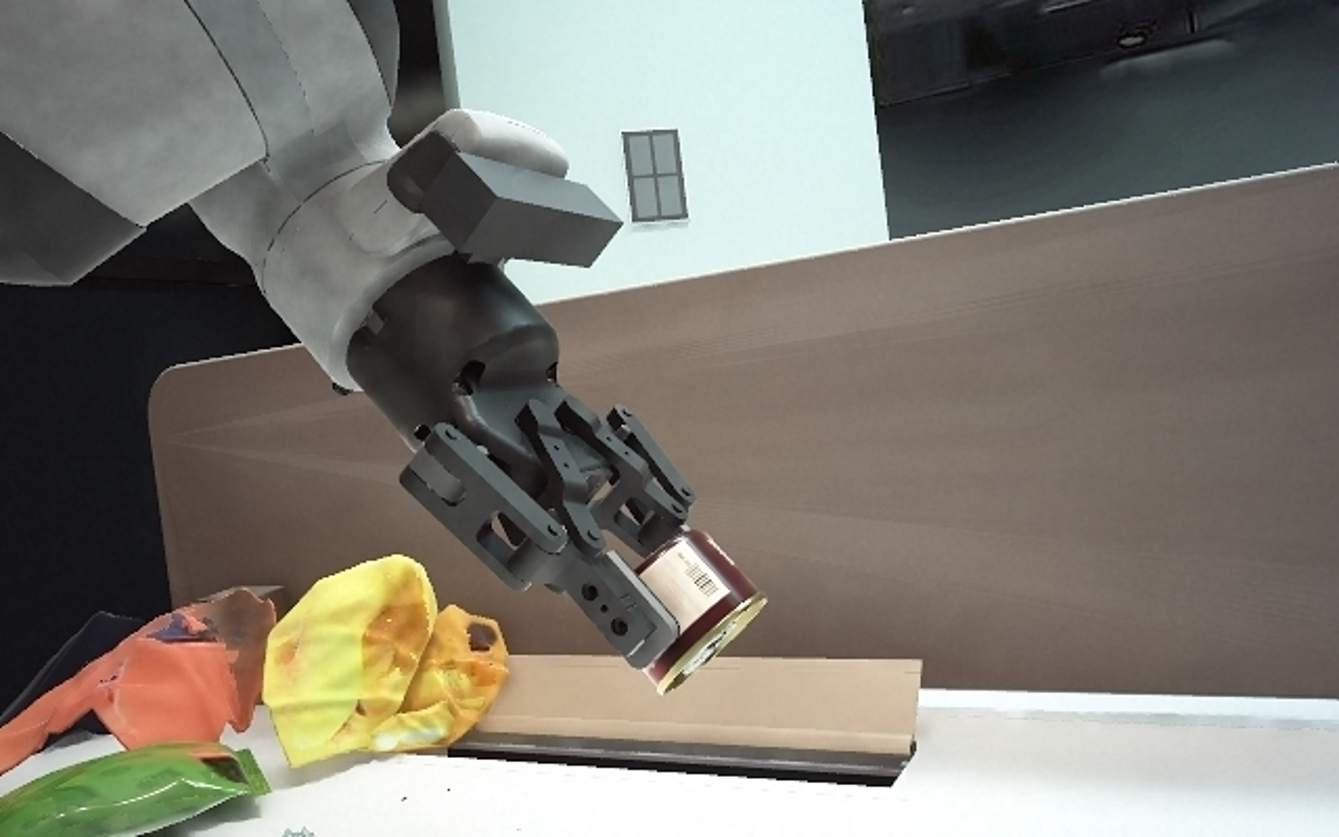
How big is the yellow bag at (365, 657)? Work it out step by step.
Physical size ≈ 19.5 cm
Edges: (264, 672), (501, 639)
Apparent size = √((501 - 264)² + (672 - 639)²) = 239 px
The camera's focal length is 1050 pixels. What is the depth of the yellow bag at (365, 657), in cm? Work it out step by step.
Distance = focal length × physical size / apparent size = 1050 × 19.5 / 239 = 85.7 cm
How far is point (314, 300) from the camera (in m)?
0.403
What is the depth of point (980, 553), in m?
0.726
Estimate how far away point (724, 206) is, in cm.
217.9
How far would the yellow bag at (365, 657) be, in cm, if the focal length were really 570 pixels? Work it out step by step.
Distance = focal length × physical size / apparent size = 570 × 19.5 / 239 = 46.5 cm
